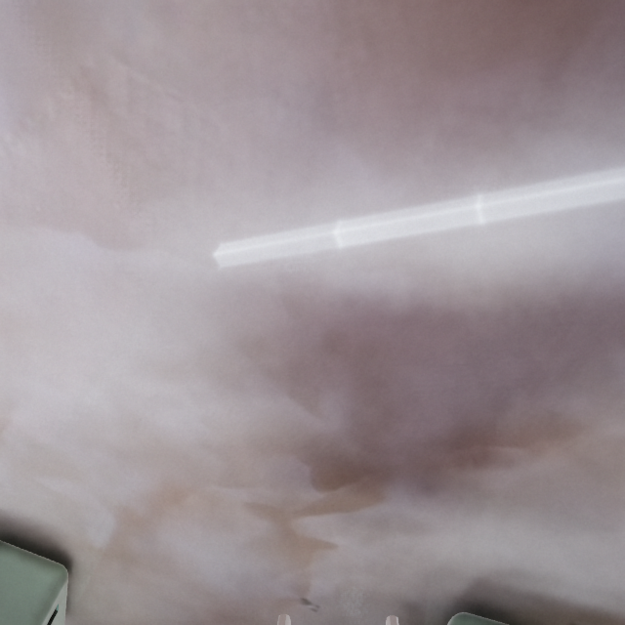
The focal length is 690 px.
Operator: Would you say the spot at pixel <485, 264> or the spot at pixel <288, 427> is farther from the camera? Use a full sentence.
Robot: Of the spot at pixel <485, 264> and the spot at pixel <288, 427>, the camera is farther from the spot at pixel <288, 427>.
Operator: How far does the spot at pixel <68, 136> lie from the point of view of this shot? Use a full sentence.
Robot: In this image, the depth of the spot at pixel <68, 136> is roughly 8.8cm.
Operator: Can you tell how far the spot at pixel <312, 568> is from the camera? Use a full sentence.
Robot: The distance between the lens and the spot at pixel <312, 568> is 14.4cm.
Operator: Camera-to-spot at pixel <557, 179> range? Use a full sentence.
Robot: From where the picture was taken, the spot at pixel <557, 179> is about 7.5cm away.
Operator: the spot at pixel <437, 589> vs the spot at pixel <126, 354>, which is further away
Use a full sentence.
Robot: In this photo, of the spot at pixel <437, 589> and the spot at pixel <126, 354>, the more distant one is the spot at pixel <437, 589>.
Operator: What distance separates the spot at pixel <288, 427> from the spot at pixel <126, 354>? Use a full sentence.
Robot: distance from the spot at pixel <288, 427> to the spot at pixel <126, 354> is roughly 2.9cm
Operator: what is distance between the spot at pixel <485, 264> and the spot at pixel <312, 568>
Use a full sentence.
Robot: Measured point to point, the spot at pixel <485, 264> and the spot at pixel <312, 568> are 8.6cm apart.
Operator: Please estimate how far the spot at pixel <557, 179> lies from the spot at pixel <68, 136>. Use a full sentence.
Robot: The actual distance between the spot at pixel <557, 179> and the spot at pixel <68, 136> is close to 5.9cm.
